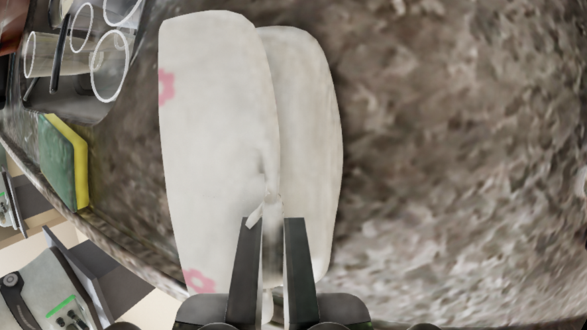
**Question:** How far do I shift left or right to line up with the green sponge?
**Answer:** left by 224 mm

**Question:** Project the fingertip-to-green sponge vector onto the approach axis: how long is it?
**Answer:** 100 mm

